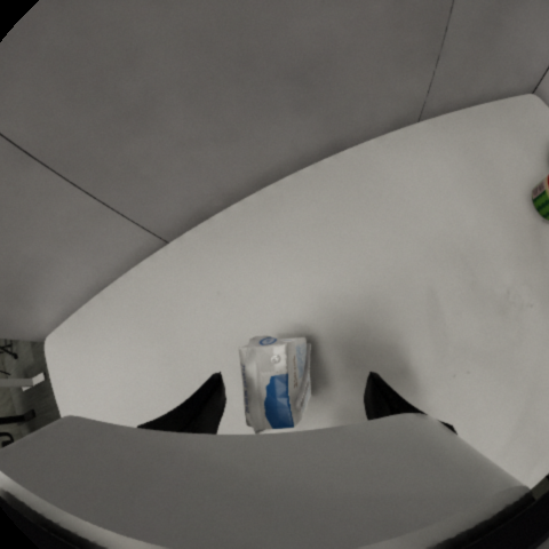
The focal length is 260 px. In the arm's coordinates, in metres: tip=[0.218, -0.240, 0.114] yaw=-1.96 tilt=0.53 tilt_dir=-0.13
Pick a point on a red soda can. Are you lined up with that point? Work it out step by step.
Red soda can: at (548, 205)
Spot straight below the gripper: (304, 372)
Error right in the picture ≈ 0.334 m
Error up in the picture ≈ 0.174 m
Picture right, in the arm's axes = (cos(yaw), sin(yaw)) = (cos(-1.96), sin(-1.96)) = (-0.379, -0.925)
Picture up, in the arm's axes = (-sin(yaw), cos(yaw)) = (0.925, -0.379)
Move = error right * picture right + error up * picture up = 0.334 * (-0.379, -0.925) + 0.174 * (0.925, -0.379) = (0.034, -0.375) m
Target = tip + move = (0.218, -0.240) + (0.034, -0.375) = (0.252, -0.615) m
Distance to move = sqrt(0.034^2 + (-0.375)^2) = 0.377 m
Lined up (within 0.02 m)? 0.377 >= 0.02, so no
